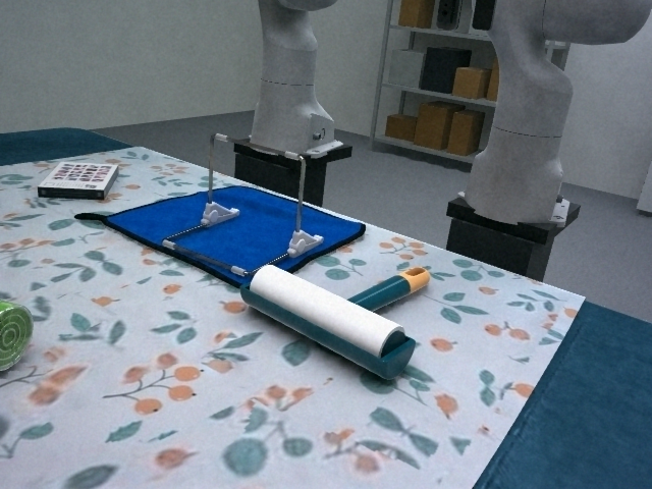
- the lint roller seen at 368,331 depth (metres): 0.524
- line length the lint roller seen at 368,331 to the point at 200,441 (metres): 0.173
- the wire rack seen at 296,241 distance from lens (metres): 0.745
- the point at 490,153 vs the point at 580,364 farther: point at 490,153
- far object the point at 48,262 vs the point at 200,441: point at 48,262
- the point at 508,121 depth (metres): 0.910
